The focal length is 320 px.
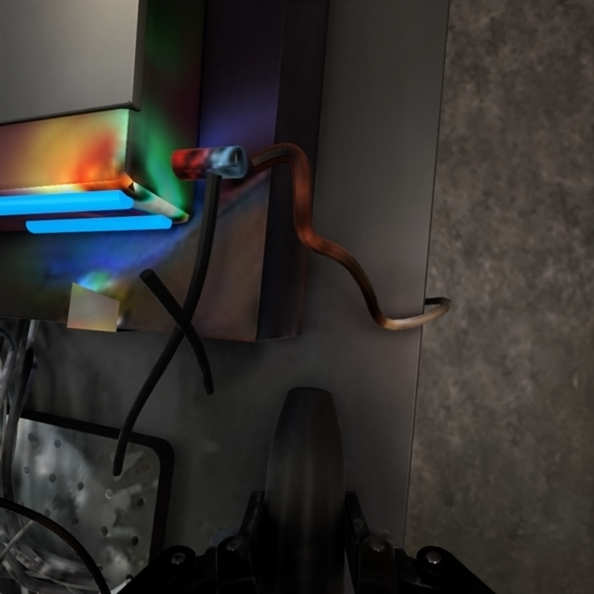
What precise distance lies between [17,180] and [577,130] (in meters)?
1.279

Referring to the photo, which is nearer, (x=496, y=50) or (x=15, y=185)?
(x=15, y=185)

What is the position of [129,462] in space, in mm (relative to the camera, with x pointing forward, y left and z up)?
(226, 118, -117)

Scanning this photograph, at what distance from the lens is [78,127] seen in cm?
10.9

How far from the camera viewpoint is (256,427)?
223mm

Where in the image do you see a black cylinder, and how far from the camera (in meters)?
[319,554], 0.131 meters

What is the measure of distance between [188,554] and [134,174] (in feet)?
0.436

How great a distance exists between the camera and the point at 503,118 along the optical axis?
965 mm

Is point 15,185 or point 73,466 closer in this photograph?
point 15,185

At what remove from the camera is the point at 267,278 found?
0.141 m

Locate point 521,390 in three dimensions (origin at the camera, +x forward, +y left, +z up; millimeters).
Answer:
(879, -615, -255)

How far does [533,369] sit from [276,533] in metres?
0.995

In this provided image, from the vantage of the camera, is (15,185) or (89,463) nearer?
(15,185)

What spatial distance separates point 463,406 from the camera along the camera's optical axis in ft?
2.980

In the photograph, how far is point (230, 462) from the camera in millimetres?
225

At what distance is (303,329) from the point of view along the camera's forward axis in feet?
0.723

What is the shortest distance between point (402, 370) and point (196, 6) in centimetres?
21.6

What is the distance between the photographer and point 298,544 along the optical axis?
0.434ft
